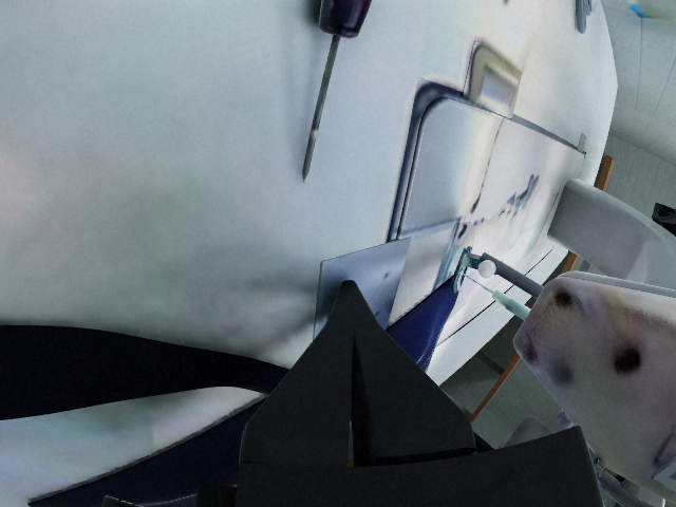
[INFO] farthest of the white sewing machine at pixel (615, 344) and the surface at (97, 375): white sewing machine at pixel (615, 344)
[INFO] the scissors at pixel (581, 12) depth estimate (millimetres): 146
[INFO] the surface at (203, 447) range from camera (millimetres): 108
